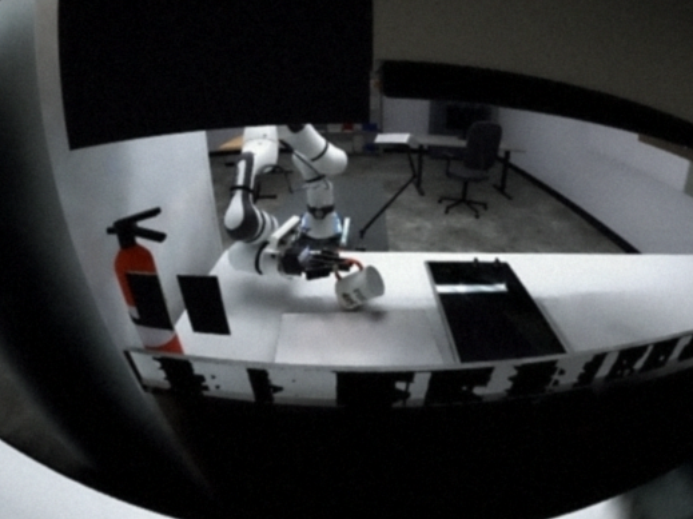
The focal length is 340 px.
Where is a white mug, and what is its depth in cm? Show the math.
Pixel: (351, 286)
Edge pixels: (335, 290), (378, 272)
Apparent span = √((378 − 335)² + (290 − 272)²) = 47 px
Physical span ≈ 11.7 cm
Distance = focal length × physical span / apparent span = 340 × 11.7 / 47 = 84.6 cm
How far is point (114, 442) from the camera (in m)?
0.88
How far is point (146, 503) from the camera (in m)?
1.01
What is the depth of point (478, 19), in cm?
31.2
